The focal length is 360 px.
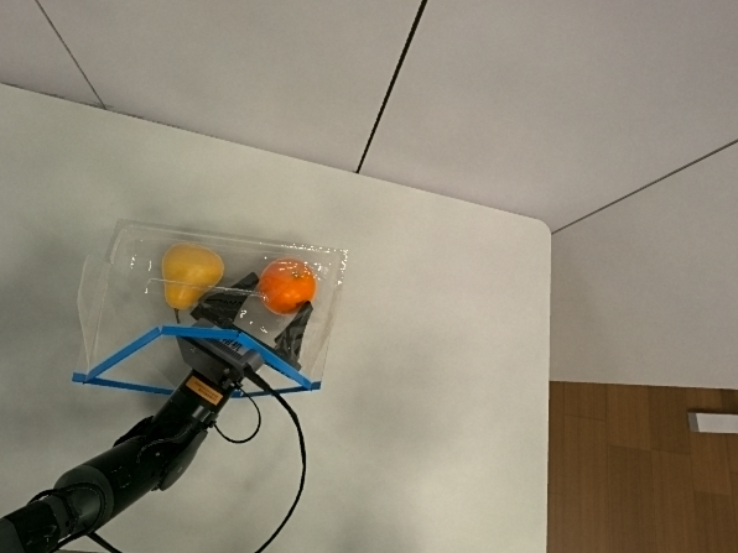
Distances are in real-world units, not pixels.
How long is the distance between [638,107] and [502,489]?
0.53 meters

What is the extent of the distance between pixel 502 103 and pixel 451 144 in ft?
0.30

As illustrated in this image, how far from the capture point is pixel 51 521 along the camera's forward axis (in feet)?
0.89

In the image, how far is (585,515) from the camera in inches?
52.75

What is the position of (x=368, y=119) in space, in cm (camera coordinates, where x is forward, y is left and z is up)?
(48.9, 0.2, 21.2)

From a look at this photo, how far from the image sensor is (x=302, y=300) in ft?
1.56

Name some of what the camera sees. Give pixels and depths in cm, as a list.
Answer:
- clear zip bag [249,278]: 39.9 cm

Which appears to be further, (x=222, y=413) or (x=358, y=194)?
(x=358, y=194)

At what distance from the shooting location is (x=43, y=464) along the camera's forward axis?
0.42 m

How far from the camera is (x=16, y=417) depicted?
42.8 cm

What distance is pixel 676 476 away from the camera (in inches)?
57.59

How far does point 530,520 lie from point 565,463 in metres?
1.01

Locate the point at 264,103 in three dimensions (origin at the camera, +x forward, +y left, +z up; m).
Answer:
(0.484, 0.141, 0.234)

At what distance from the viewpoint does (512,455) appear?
1.843 ft

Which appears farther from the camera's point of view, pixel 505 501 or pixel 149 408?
pixel 505 501

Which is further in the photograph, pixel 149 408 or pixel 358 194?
pixel 358 194

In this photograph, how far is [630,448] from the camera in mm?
1445

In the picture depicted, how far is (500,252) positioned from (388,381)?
298 mm
